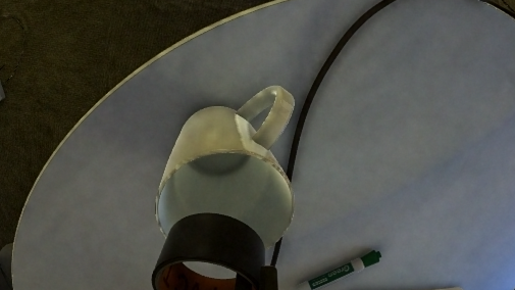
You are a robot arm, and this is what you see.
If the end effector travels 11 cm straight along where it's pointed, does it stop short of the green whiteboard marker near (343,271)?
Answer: Yes.
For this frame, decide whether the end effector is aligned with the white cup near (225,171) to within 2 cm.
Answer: No.
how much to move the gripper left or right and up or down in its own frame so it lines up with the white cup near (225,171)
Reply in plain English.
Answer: It's 3.5 cm to the left and 3.0 cm down.
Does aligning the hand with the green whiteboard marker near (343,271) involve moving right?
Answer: Yes.
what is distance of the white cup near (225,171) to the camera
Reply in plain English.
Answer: Approximately 26.5 cm.
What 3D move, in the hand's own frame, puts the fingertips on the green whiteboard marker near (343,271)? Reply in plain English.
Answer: In the end effector's own frame, reaching the green whiteboard marker near (343,271) takes a move of 10.1 cm to the right, 19.5 cm down and 16.7 cm forward.
